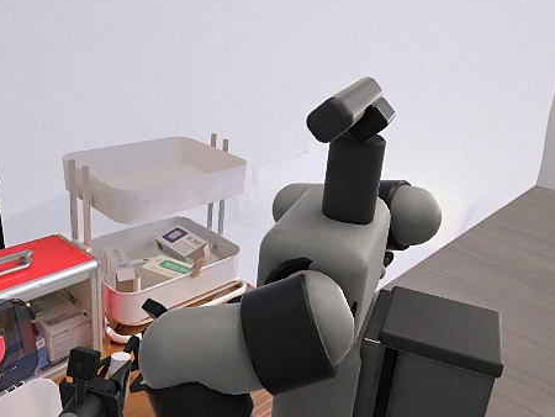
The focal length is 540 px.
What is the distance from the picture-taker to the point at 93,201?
49.85 inches

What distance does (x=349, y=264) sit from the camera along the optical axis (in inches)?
20.82

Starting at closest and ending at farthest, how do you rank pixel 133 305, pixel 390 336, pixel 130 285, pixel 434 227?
1. pixel 390 336
2. pixel 434 227
3. pixel 133 305
4. pixel 130 285

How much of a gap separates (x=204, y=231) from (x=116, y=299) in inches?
16.59

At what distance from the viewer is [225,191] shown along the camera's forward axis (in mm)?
1390

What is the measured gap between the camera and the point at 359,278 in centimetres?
53.5

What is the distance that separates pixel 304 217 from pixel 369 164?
0.09m

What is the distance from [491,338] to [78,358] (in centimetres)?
57.5

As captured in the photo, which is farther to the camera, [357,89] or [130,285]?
[130,285]

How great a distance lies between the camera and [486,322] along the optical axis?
618mm

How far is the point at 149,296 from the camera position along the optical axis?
1318 millimetres

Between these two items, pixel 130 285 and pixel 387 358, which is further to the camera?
pixel 130 285

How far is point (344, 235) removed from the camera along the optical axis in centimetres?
55.5

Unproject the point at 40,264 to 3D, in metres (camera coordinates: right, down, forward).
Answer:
(-0.494, 0.116, 1.124)

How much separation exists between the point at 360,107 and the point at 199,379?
290 mm

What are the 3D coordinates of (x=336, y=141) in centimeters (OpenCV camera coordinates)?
(6.2, -7.1, 56.2)

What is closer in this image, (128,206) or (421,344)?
(421,344)

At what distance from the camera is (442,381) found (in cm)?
58.3

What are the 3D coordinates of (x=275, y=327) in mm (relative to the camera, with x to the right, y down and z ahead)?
(-1, 99, 457)

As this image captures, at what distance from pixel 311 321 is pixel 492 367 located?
0.22 m

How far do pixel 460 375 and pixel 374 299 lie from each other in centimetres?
15.1

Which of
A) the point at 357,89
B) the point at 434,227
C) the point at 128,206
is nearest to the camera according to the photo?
the point at 357,89

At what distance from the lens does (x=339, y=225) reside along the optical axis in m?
0.58
